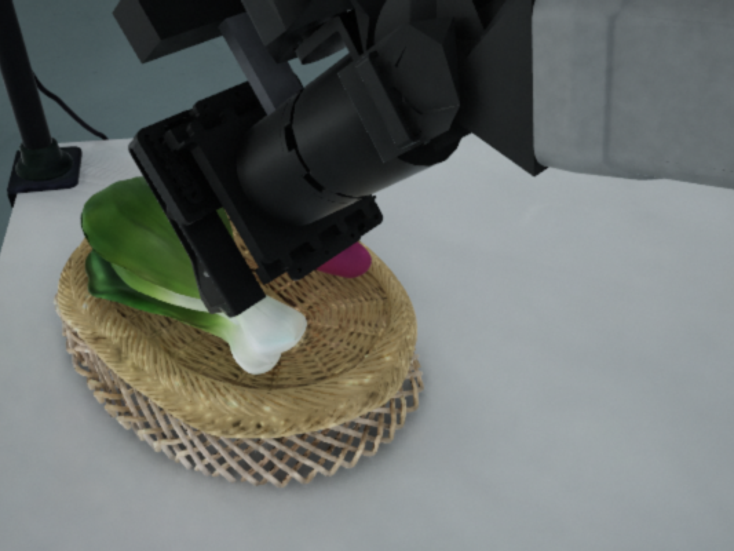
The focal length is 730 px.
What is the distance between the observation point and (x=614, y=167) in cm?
20.8

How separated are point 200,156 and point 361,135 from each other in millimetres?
106

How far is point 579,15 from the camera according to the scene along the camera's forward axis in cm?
19.0

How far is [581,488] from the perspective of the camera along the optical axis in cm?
50.1

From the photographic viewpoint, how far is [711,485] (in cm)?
50.6

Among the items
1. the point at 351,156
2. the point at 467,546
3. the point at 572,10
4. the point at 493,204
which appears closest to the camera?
the point at 572,10

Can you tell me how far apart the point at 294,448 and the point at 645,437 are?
0.258m

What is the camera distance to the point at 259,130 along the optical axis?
34.4 cm

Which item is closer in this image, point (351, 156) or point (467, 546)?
point (351, 156)

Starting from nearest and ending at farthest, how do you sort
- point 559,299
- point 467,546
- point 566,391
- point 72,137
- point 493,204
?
point 467,546, point 566,391, point 559,299, point 493,204, point 72,137

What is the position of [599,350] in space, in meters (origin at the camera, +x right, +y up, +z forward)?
(0.193, -0.062, 0.599)

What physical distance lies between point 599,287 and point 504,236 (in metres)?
0.105

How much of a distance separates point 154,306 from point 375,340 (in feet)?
0.502

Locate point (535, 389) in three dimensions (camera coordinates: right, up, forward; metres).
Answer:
(0.131, -0.089, 0.566)

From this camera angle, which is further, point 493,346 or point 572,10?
point 493,346

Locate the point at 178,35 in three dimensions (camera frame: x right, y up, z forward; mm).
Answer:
(-82, 104, 319)

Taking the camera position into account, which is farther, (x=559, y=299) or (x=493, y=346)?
(x=559, y=299)

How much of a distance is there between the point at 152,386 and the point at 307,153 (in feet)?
0.772

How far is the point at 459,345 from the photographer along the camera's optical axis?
599 mm

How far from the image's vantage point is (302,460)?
0.480 m

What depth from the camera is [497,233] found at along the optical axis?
0.713 meters

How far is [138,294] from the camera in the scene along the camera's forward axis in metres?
0.512

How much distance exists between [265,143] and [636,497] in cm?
35.4
